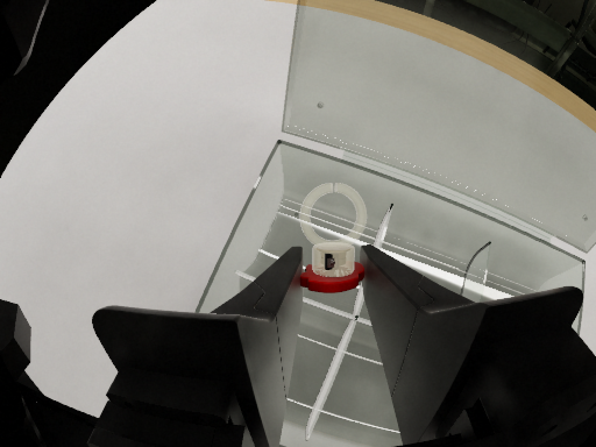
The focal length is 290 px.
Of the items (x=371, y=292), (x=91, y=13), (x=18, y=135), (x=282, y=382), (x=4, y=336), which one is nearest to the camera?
(x=4, y=336)

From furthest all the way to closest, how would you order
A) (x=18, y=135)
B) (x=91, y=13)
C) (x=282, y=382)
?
1. (x=91, y=13)
2. (x=18, y=135)
3. (x=282, y=382)

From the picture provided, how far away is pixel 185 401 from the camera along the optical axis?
40mm

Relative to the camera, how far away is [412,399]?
0.199ft

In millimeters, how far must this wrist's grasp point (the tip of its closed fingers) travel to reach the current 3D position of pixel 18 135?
1296

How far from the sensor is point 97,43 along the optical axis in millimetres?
885

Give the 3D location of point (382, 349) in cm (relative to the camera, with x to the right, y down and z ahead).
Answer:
(2.7, 4.0, 8.4)

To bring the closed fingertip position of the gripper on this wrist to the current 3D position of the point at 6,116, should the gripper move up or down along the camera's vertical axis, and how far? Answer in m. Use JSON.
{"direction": "up", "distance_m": 0.406}

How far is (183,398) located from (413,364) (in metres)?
0.052

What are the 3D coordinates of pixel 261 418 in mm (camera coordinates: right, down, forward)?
(-7, 39, 49)

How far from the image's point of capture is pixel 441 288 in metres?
0.068

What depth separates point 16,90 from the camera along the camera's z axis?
0.628 metres

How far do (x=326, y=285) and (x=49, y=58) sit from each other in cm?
133.8

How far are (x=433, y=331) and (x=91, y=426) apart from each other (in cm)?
7.5

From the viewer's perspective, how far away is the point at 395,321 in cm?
7.4

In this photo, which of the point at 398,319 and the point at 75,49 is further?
the point at 75,49

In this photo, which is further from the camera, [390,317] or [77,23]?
[77,23]

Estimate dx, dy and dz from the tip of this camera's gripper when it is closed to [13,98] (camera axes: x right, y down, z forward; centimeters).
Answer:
(-105.4, -47.2, 51.6)

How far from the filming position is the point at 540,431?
0.023m

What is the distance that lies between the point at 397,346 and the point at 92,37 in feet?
4.754

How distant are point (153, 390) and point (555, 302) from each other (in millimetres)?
73

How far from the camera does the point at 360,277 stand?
9.7 centimetres

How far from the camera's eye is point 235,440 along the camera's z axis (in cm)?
3.8

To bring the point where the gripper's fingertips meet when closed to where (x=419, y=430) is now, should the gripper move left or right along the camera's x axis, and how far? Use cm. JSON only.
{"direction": "right", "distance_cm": 1.8}

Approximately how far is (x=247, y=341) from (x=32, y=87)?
1312 millimetres

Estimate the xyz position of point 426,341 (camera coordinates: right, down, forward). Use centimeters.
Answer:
(2.8, 2.6, 5.6)

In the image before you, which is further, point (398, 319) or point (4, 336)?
point (398, 319)
